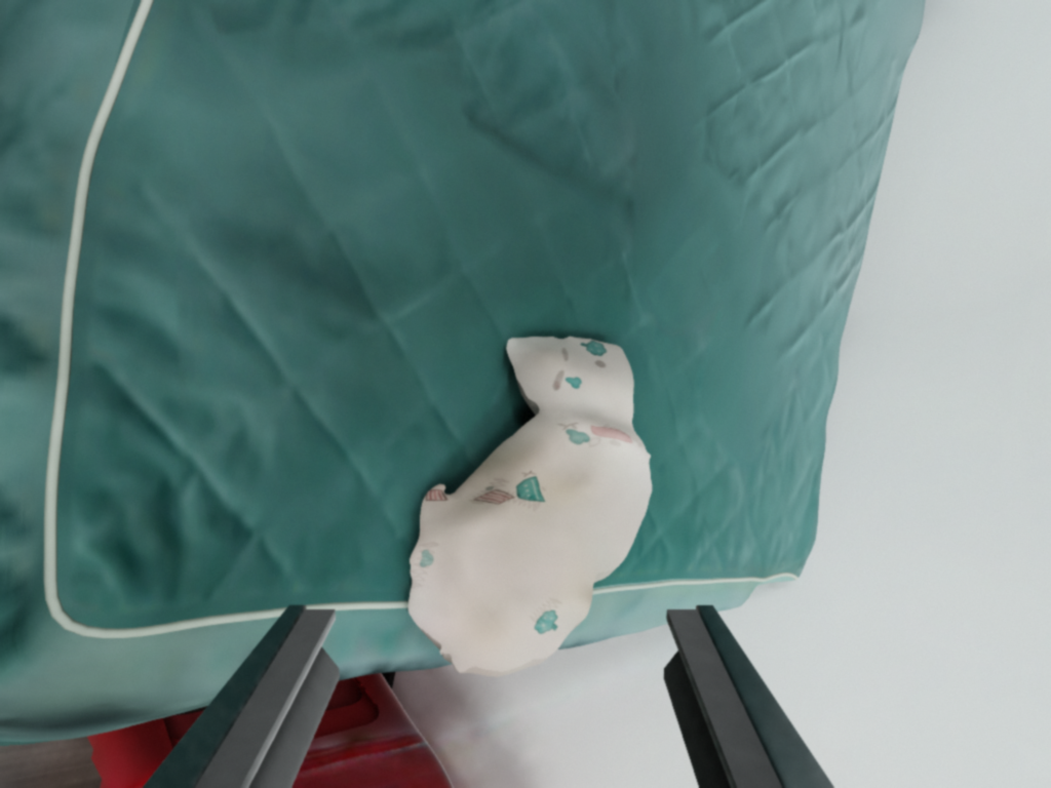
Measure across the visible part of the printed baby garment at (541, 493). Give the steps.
Real size: about 17.8 cm
Endpoints: (452, 663), (620, 347)
Apparent size = sqrt((620 - 452)^2 + (663 - 347)^2) = 358 px
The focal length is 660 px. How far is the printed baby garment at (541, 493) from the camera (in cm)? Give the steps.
Distance = focal length * real size / apparent size = 660 * 17.8 / 358 = 32.8 cm
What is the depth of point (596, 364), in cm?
33.5
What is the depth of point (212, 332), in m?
0.25
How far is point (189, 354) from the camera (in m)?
0.24
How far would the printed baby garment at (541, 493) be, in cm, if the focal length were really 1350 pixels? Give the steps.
Distance = focal length * real size / apparent size = 1350 * 17.8 / 358 = 67.1 cm
